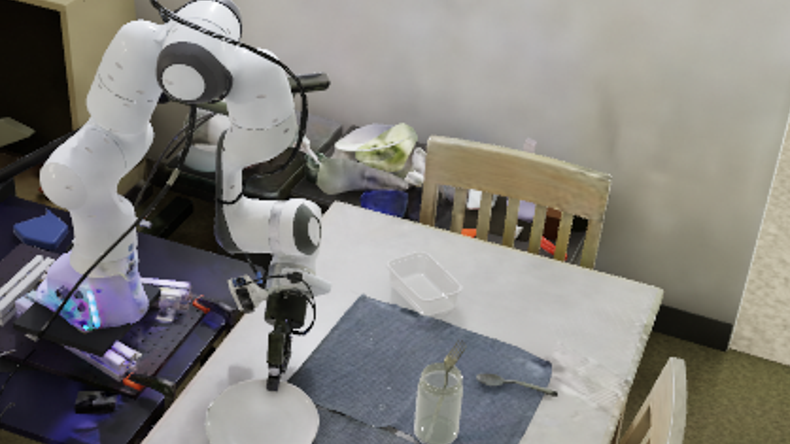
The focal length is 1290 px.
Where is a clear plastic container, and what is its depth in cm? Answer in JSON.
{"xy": [418, 291], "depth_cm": 264.1}
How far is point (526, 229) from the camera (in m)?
3.373
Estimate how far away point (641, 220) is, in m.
3.621
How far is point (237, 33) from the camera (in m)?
2.127
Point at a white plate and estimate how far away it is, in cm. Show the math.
Location: (267, 427)
Endpoints: (206, 422), (318, 422)
Span in the image = 318 − 206 = 112 px
True span ≈ 19.6 cm
Depth = focal length × true span ÷ span in the image = 1290 × 19.6 ÷ 112 = 225.8 cm
